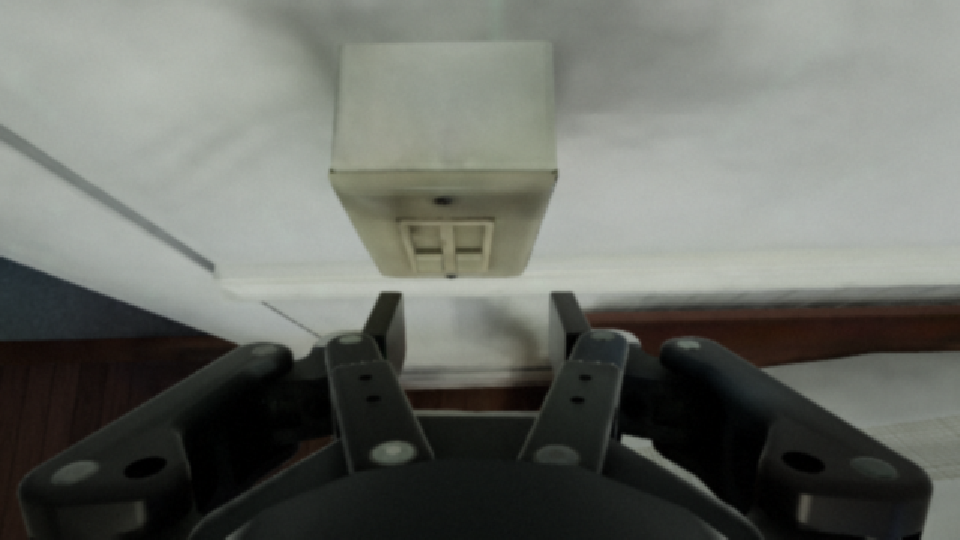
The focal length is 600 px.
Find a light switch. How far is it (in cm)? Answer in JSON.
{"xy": [428, 177], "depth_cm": 18.1}
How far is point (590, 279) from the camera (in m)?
0.441
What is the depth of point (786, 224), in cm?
38.1
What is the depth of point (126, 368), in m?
1.328
